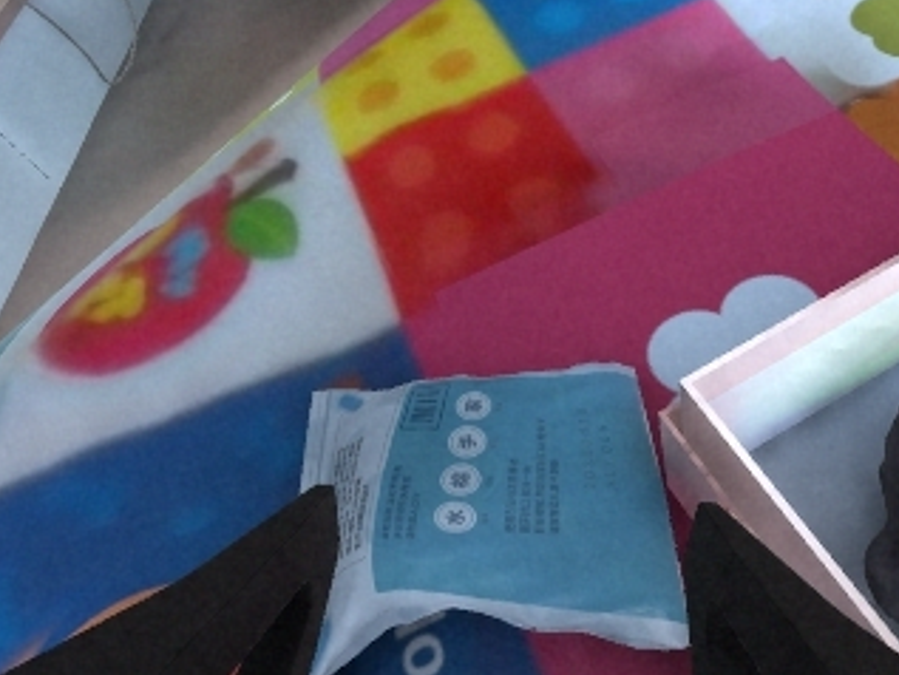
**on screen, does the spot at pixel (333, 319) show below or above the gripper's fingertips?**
In the photo, the spot at pixel (333, 319) is above the gripper's fingertips.

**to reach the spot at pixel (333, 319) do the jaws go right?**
no

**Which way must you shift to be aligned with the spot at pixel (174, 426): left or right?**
Left, that's it.

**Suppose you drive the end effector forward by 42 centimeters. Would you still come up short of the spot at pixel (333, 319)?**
no

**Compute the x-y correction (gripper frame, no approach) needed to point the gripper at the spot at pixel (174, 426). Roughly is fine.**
It's 14 centimeters to the left and 8 centimeters down in the gripper's frame.

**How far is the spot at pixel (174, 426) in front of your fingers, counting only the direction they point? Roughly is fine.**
Around 14 centimeters to go.

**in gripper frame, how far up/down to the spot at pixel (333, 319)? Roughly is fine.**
The gripper's vertical error to the spot at pixel (333, 319), expressed in its own frame, is 5 centimeters down.

